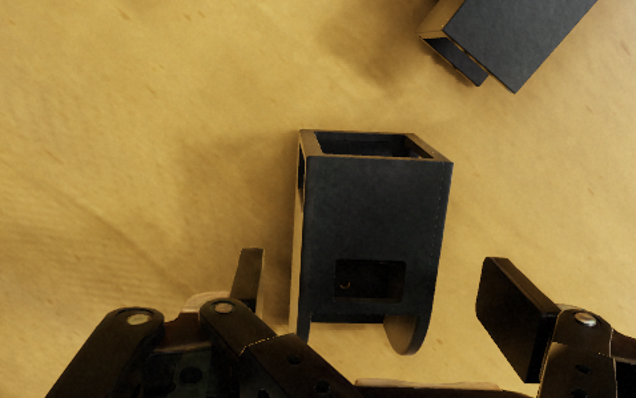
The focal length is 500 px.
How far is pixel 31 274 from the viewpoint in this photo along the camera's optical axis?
0.197m

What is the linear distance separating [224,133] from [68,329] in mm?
107

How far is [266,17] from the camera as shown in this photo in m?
0.176

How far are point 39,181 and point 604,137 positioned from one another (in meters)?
0.217

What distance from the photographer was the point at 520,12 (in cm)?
14.9

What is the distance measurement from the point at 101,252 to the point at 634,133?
21.3 centimetres

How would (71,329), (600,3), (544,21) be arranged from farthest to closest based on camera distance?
(71,329), (600,3), (544,21)

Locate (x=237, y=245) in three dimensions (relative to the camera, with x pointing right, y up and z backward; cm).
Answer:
(-3.2, -1.9, -20.0)

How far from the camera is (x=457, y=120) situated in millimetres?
192

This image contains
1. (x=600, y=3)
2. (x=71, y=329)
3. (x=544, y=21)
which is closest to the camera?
(x=544, y=21)

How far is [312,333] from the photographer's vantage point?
0.215 metres

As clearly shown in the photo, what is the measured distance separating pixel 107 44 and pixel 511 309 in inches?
6.19

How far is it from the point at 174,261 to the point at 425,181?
0.107 metres

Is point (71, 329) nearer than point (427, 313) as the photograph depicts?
No

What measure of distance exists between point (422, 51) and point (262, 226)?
0.089 m

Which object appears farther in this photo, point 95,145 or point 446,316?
point 446,316

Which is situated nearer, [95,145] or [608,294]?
[95,145]

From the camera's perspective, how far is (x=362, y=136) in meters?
0.186

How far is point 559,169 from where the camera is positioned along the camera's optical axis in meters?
0.201

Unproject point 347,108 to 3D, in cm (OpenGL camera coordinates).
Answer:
(1.1, 3.3, -18.8)

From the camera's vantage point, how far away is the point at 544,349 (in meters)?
0.132

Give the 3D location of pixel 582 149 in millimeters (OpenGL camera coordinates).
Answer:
(102, 19, -200)

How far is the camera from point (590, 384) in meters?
0.092
